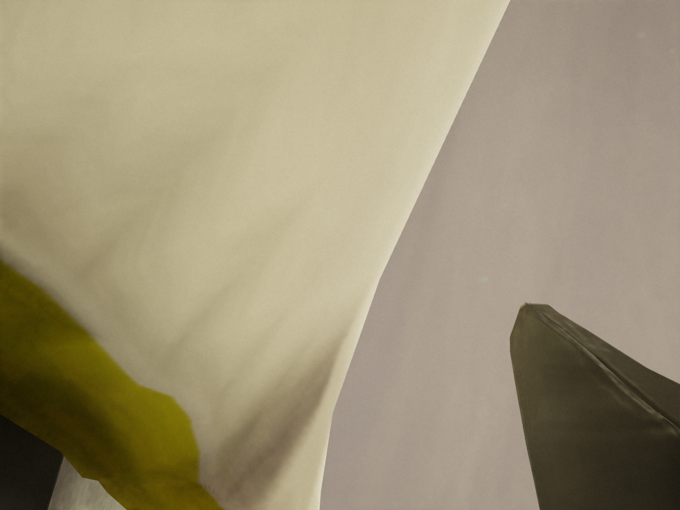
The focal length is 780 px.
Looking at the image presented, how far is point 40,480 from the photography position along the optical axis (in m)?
0.127

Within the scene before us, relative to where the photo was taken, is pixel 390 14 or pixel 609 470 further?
pixel 609 470

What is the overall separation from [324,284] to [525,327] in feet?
0.153

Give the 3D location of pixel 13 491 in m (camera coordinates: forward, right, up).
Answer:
(0.117, -0.049, -0.036)

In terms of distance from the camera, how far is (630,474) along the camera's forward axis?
97 millimetres

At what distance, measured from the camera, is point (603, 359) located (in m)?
0.110

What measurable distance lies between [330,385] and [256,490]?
0.028 m

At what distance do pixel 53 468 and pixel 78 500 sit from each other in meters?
0.082

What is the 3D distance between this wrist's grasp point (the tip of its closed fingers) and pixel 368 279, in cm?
1.3

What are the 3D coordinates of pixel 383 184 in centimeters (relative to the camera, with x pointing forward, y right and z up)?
(11.0, 0.6, 1.0)

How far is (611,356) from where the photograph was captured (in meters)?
0.112

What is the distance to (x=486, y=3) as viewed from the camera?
0.356 ft

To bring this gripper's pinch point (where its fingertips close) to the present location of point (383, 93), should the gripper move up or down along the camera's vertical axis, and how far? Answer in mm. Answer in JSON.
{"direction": "up", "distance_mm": 23}

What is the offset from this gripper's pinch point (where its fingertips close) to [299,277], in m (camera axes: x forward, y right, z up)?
(-0.045, 0.002, 0.003)

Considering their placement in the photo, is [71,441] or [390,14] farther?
[71,441]

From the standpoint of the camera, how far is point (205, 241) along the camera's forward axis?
0.212 feet

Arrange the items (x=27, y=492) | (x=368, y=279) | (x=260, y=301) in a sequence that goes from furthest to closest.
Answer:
(x=368, y=279) > (x=27, y=492) > (x=260, y=301)

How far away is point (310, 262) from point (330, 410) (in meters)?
0.075

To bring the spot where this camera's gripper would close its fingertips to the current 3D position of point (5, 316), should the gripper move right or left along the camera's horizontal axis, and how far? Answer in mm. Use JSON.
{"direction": "left", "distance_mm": 17}

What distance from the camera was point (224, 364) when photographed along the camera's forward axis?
0.091 m

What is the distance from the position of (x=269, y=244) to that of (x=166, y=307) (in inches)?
0.65

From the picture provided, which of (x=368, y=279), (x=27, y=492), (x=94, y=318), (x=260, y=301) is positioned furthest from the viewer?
(x=368, y=279)

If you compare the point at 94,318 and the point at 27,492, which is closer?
the point at 94,318

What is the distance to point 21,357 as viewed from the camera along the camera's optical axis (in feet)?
0.209

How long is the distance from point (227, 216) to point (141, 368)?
1.7 cm

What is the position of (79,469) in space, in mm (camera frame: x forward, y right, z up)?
(102, -34, -28)

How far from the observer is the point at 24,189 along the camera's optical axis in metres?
0.041
